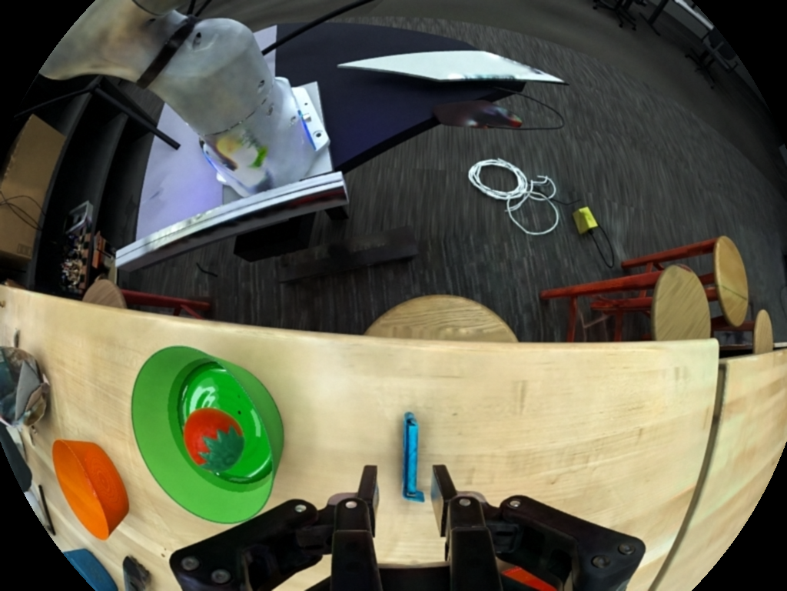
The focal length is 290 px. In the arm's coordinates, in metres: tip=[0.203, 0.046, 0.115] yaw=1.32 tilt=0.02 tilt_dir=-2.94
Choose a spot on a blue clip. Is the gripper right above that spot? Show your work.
Blue clip: at (407, 475)
Going straight down, the gripper lands at: (402, 448)
Offset right in the picture ≈ 0.004 m
Offset up in the picture ≈ -0.015 m
Picture right, in the arm's axes = (cos(yaw), sin(yaw)) = (cos(1.32), sin(1.32)) = (0.248, 0.969)
Picture up, in the arm's axes = (-sin(yaw), cos(yaw)) = (-0.969, 0.248)
Move = offset right · picture right + offset up · picture up = 0.004 · (0.248, 0.969) + (-0.015) · (-0.969, 0.248) = (0.016, 0.000) m
New position = tip + move = (0.203, 0.046) + (0.016, 0.000) = (0.219, 0.046) m
Length of the move = √(0.016² + 0.000²) = 0.016 m
Lined up (within 0.02 m)? 0.016 < 0.02, so yes
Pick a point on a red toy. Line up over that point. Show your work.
Red toy: at (217, 427)
Going straight down, the gripper lands at: (402, 448)
Offset right in the picture ≈ -0.114 m
Offset up in the picture ≈ 0.015 m
Picture right, in the arm's axes = (cos(yaw), sin(yaw)) = (cos(1.32), sin(1.32)) = (0.248, 0.969)
Picture up, in the arm's axes = (-sin(yaw), cos(yaw)) = (-0.969, 0.248)
Move = offset right · picture right + offset up · picture up = -0.114 · (0.248, 0.969) + 0.015 · (-0.969, 0.248) = (-0.043, -0.107) m
New position = tip + move = (0.203, 0.046) + (-0.043, -0.107) = (0.160, -0.061) m
Length of the move = √((-0.043)² + (-0.107)²) = 0.115 m
Already lined up (within 0.02 m)? 0.115 ≥ 0.02, so no
